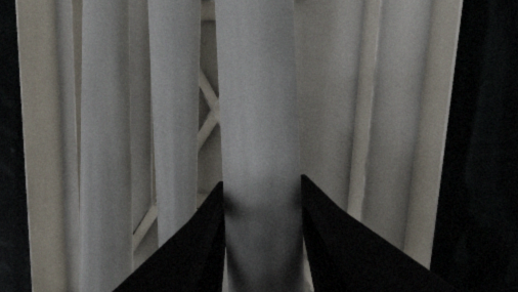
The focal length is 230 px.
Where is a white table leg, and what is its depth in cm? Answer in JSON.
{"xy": [262, 41], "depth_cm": 8.3}
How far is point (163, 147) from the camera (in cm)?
17.3
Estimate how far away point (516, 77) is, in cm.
20.5
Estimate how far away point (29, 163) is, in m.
0.230
